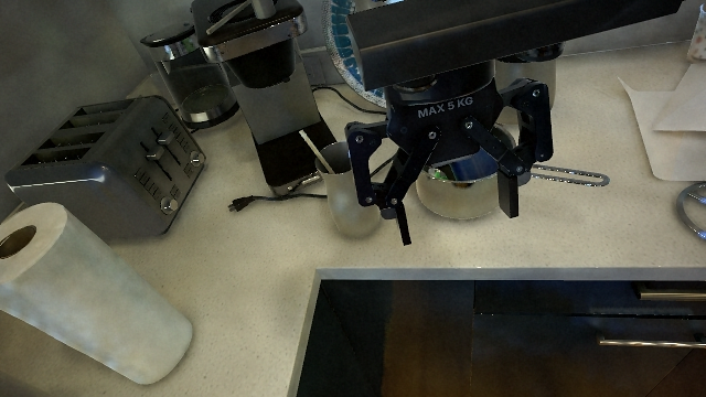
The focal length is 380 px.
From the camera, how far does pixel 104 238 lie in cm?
82.1

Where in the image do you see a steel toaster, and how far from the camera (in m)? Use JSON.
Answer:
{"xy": [153, 162], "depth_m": 0.762}

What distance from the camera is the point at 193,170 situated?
0.878 meters

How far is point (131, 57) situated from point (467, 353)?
120.8 cm

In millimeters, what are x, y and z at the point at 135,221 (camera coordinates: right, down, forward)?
(-425, 44, 740)

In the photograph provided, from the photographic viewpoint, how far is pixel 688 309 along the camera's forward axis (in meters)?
0.644

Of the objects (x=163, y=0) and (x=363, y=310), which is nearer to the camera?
(x=363, y=310)

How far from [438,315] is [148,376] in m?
0.515

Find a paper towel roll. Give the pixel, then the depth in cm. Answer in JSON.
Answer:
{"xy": [78, 271], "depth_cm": 42.4}

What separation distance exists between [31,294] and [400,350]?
729 millimetres

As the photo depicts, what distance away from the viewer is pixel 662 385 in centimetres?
86.1

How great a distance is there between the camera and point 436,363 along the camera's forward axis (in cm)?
93.6

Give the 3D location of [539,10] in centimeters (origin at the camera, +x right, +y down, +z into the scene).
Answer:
(7.6, -7.6, 15.4)

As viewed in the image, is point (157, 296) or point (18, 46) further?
point (18, 46)

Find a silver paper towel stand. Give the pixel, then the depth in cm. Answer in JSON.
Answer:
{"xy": [701, 232], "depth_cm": 55.4}

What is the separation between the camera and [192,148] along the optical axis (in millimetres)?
883

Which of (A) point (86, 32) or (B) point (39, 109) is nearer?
(B) point (39, 109)

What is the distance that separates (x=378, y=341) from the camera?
0.886 metres

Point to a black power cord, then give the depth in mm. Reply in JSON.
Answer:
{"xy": [238, 204], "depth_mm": 789}

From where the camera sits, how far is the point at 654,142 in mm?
700

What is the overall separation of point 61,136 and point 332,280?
61.7cm
